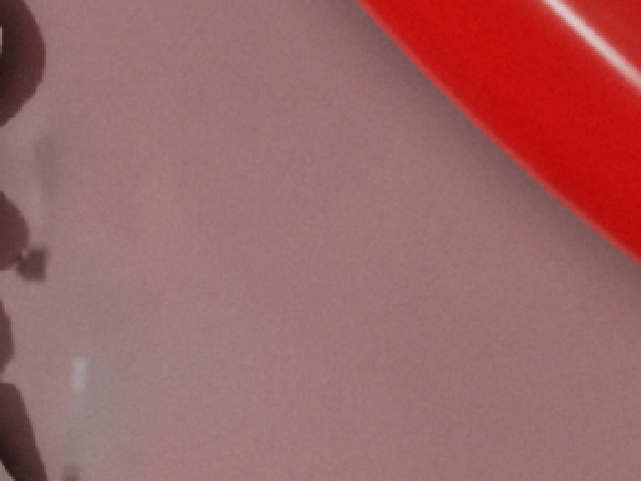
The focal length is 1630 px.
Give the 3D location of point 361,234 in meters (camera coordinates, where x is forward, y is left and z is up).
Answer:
(0.134, -0.003, 0.000)

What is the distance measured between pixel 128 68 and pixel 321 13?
0.053 ft

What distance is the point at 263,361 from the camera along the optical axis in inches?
5.25

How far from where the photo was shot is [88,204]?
133 millimetres

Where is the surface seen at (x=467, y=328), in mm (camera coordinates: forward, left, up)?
(134, -12, -7)

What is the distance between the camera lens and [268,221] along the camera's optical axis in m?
0.134

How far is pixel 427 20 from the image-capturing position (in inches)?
4.17

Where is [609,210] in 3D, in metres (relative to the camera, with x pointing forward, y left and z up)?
(0.107, -0.018, 0.002)

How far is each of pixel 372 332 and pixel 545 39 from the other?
3.7 cm

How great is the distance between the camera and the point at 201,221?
13.3 centimetres

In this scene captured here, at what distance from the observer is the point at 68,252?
0.133 m

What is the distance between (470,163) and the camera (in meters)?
0.134

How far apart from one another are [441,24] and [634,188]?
0.63 inches

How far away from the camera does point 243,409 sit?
0.437 feet

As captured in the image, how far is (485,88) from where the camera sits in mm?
106
